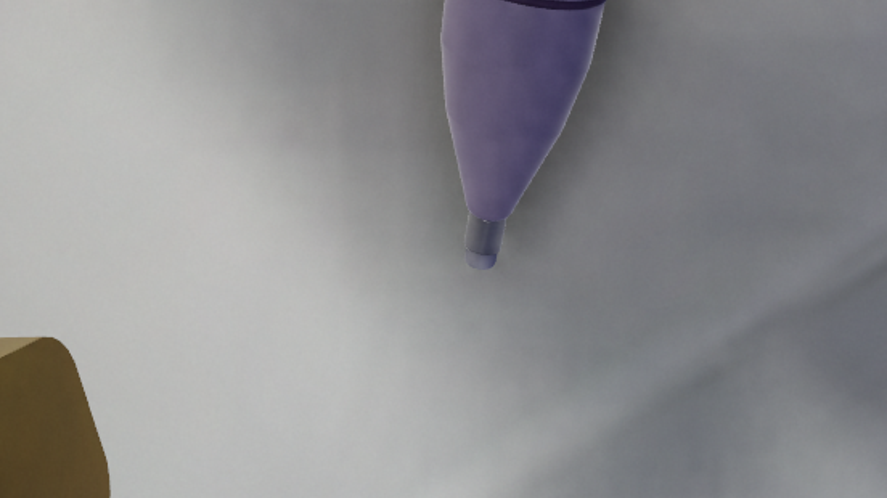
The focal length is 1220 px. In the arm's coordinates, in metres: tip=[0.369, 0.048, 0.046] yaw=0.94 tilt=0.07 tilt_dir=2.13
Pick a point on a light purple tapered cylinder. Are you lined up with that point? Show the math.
Light purple tapered cylinder: pixel (498, 58)
Spot straight below the gripper: (565, 7)
Error right in the image ≈ -0.009 m
Error up in the image ≈ -0.006 m
Image right, in the arm's axes = (cos(yaw), sin(yaw)) = (cos(0.94), sin(0.94)) = (0.590, 0.808)
Image up, in the arm's axes = (-sin(yaw), cos(yaw)) = (-0.808, 0.590)
Move = error right * image right + error up * image up = -0.009 * (0.590, 0.808) + (-0.006) * (-0.808, 0.590) = (0.000, -0.011) m
Goal = tip + move = (0.369, 0.048) + (0.000, -0.011) = (0.369, 0.037) m
Length of the move = sqrt(0.000^2 + (-0.011)^2) = 0.011 m
Lined up (within 0.02 m)? 0.011 < 0.02, so yes
